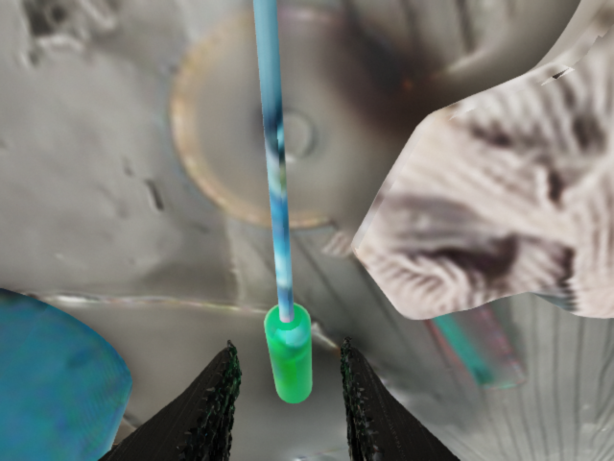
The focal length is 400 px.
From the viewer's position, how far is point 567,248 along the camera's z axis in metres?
0.086

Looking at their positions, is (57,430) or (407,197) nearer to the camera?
(407,197)

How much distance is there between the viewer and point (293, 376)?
0.491 feet

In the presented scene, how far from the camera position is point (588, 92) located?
0.072 m

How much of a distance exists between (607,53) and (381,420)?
0.088 metres

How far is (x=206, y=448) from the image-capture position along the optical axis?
102mm

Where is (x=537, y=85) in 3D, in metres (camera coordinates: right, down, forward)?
(0.043, -0.027, 0.075)

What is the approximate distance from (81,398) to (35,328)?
0.031 m

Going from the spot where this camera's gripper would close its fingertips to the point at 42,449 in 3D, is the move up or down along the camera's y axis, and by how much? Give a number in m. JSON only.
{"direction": "down", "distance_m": 0.026}

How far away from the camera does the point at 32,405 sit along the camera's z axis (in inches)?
5.28

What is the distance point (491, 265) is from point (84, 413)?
15.2 centimetres

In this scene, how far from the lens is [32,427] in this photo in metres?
0.131

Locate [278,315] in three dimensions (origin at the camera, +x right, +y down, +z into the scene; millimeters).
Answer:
(-9, 28, 134)

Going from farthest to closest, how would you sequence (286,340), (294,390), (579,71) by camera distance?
(294,390)
(286,340)
(579,71)

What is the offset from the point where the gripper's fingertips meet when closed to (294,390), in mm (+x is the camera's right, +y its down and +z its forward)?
(1, 18, 13)

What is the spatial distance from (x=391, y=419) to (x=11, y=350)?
0.130 metres

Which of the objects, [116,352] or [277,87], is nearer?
[277,87]

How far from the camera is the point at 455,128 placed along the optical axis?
0.261 ft

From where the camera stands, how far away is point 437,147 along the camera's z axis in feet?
0.268

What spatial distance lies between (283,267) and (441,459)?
62 mm

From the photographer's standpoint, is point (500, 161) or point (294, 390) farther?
point (294, 390)

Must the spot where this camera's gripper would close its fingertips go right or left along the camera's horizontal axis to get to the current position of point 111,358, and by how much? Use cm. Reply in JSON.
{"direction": "left", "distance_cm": 7.8}

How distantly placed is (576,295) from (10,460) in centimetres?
16.9

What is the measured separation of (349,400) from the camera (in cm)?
13.0

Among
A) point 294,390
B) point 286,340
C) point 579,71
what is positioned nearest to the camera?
point 579,71

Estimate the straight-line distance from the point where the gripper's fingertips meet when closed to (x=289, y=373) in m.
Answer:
0.007

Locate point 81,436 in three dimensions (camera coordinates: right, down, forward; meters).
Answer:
(-0.083, 0.076, 0.147)
